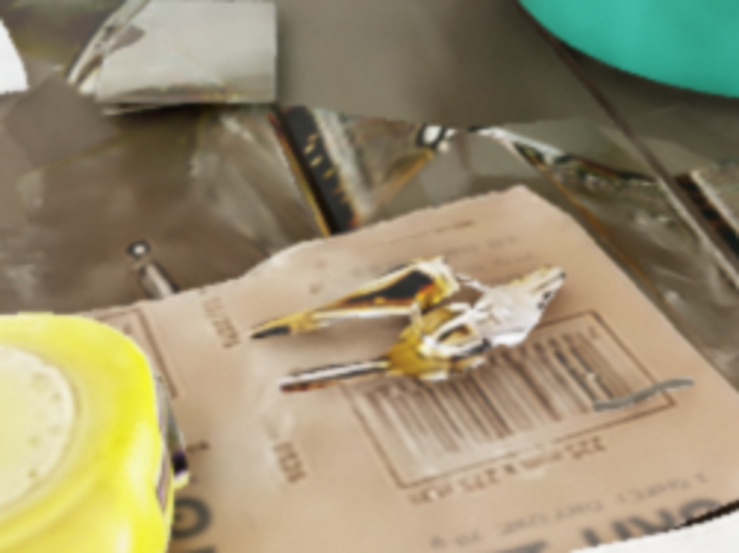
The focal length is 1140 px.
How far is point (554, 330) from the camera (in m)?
0.302
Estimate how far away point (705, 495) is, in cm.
25.8
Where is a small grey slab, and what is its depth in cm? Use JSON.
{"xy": [213, 54], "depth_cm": 41.0}
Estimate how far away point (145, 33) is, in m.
0.421
